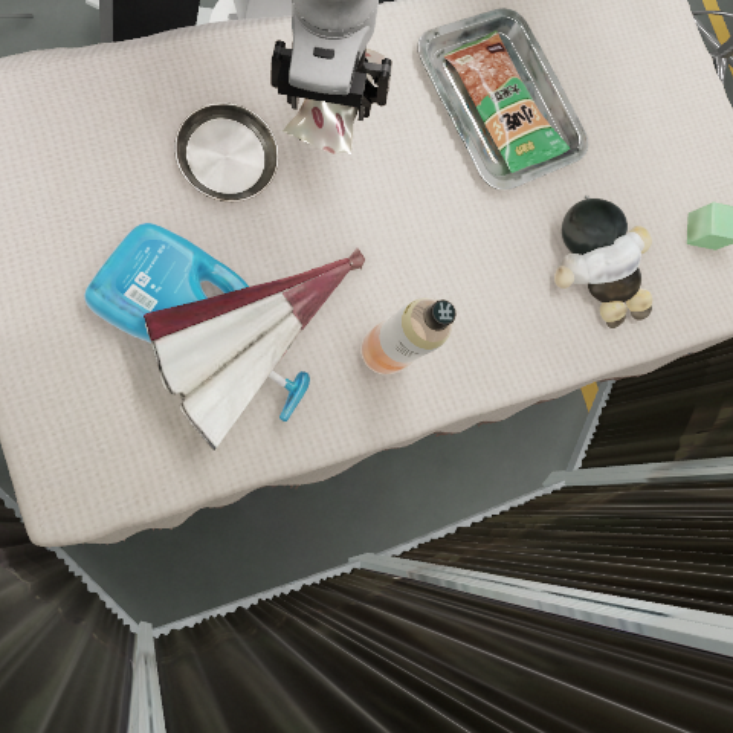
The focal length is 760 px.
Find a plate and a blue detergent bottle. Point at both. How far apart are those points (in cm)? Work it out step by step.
Plate: pixel (220, 168), depth ≈ 103.0 cm
Blue detergent bottle: pixel (171, 281), depth ≈ 92.2 cm
Gap in the image plane ≈ 17.3 cm
Depth gap = 103.0 − 92.2 = 10.8 cm
Distance = √(gap in the image plane² + depth gap²) = √(17.3² + 10.8²) = 20.4 cm
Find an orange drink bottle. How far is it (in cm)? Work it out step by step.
Location: (396, 335)
Edges: (391, 316), (418, 357)
Span in pixels = √((418 − 391)² + (357 − 316)²) = 49 px
Real span ≈ 5.8 cm
Depth = focal length × real span / span in pixels = 760 × 5.8 / 49 = 90.0 cm
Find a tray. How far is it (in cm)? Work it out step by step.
Location: (480, 138)
Edges: (462, 18), (544, 175)
Span in pixels = √((544 − 462)² + (175 − 18)²) = 177 px
Real span ≈ 26.5 cm
Depth = focal length × real span / span in pixels = 760 × 26.5 / 177 = 113.8 cm
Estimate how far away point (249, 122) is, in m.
1.047
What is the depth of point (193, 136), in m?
1.031
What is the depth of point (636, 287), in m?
1.080
